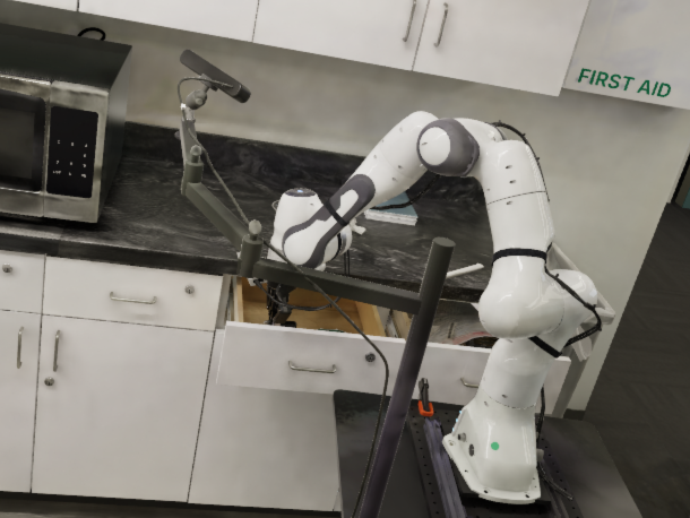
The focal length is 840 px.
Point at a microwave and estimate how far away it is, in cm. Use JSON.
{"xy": [22, 102], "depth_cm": 182.1}
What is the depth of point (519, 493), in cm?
154.1
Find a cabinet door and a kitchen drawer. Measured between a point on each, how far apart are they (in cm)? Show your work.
Cabinet door: pixel (108, 393), depth ≈ 212.4 cm
Kitchen drawer: pixel (162, 302), depth ≈ 203.1 cm
Offset across the image ≈ 28.3 cm
Depth offset = 212.4 - 203.1 = 9.3 cm
Straight-line distance = √(offset across the image² + depth offset²) = √(28.3² + 9.3²) = 29.8 cm
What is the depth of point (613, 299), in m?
2.954
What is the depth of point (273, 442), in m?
2.265
